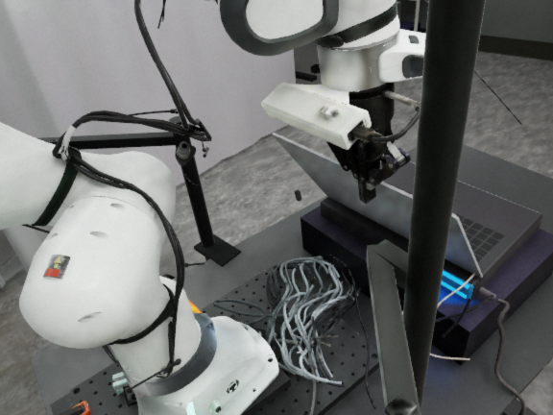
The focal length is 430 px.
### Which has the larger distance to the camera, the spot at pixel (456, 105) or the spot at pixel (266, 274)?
That's the spot at pixel (266, 274).

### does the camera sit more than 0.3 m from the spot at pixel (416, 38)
Yes

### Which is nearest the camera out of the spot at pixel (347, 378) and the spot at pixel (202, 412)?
Should be the spot at pixel (202, 412).

